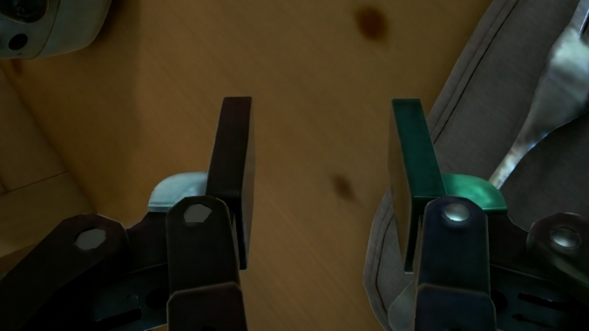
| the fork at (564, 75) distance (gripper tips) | 3 inches |
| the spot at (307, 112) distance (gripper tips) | 5 inches |
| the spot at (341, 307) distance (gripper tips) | 7 inches |
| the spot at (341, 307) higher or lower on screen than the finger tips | lower |
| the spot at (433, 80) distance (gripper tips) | 4 inches |
